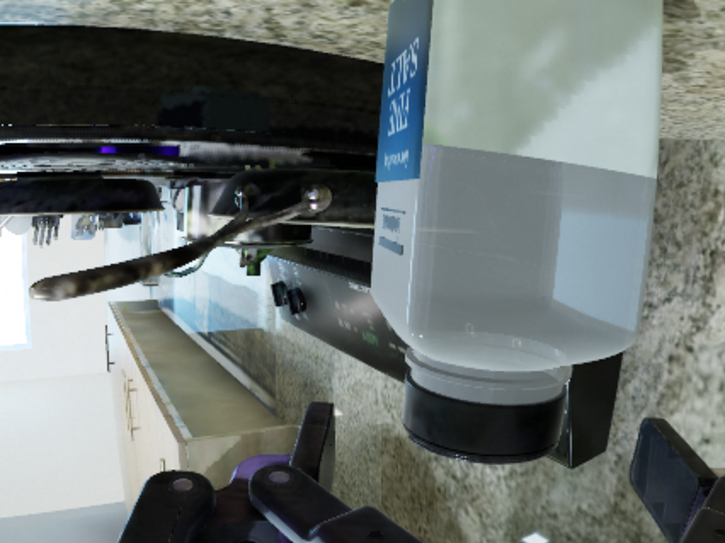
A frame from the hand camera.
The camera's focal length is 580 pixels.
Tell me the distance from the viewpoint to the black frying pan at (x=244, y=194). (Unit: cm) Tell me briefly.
45cm or so.
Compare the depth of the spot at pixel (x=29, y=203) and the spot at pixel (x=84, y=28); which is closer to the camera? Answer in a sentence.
I'd say the spot at pixel (x=84, y=28).
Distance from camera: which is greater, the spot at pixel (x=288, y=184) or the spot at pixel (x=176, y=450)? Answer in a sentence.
The spot at pixel (x=176, y=450) is further away.
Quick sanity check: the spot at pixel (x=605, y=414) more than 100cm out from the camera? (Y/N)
N.
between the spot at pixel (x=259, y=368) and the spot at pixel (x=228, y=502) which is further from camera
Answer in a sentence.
The spot at pixel (x=259, y=368) is the farther one.
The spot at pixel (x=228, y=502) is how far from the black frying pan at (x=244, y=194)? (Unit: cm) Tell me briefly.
Roughly 37cm in a straight line.
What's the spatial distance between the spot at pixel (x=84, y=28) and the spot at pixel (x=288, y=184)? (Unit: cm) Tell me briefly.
roughly 21cm
